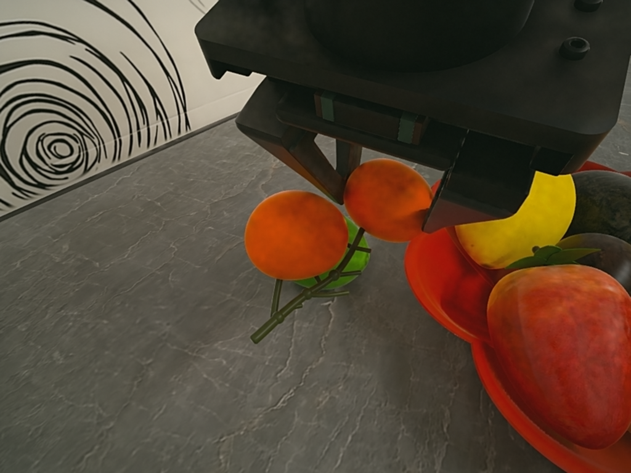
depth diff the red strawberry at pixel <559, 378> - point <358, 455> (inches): -1.4
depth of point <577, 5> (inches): 3.6
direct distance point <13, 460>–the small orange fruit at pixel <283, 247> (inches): 6.9
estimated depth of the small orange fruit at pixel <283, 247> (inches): 5.6
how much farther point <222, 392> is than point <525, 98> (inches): 5.2
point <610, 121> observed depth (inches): 2.9
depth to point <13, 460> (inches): 7.3
